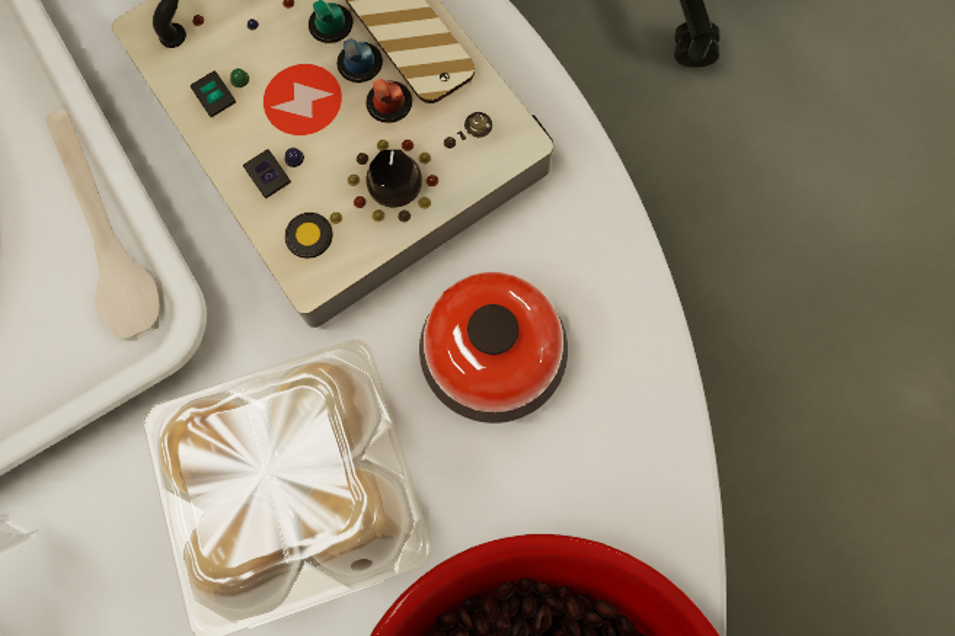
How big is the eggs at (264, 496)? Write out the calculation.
Real span ≈ 10.5 cm
Edge pixels: (166, 529), (403, 450)
Span in the image = √((403 − 166)² + (529 − 450)²) = 250 px
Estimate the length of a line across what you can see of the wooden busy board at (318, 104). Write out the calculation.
Real span ≈ 14.8 cm
Edge pixels: (209, 177), (452, 16)
Span in the image = √((452 − 209)² + (177 − 16)²) = 291 px
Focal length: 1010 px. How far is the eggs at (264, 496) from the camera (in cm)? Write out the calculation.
Depth = focal length × real span / span in the image = 1010 × 10.5 / 250 = 42.4 cm
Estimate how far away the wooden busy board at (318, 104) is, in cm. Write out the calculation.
Depth = focal length × real span / span in the image = 1010 × 14.8 / 291 = 51.4 cm
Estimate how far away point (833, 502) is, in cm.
115.7
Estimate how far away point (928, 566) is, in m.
1.130
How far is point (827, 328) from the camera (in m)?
1.221
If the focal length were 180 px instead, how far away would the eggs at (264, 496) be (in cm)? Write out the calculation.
Depth = focal length × real span / span in the image = 180 × 10.5 / 250 = 7.6 cm
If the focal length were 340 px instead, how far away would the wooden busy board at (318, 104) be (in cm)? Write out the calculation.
Depth = focal length × real span / span in the image = 340 × 14.8 / 291 = 17.3 cm
